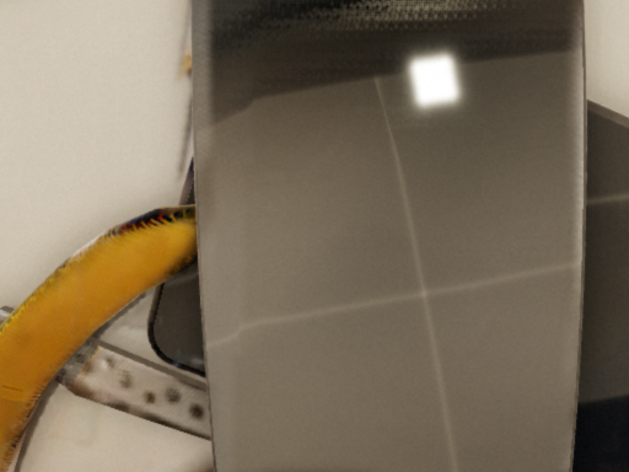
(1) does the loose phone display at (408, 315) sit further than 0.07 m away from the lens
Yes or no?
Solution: Yes.
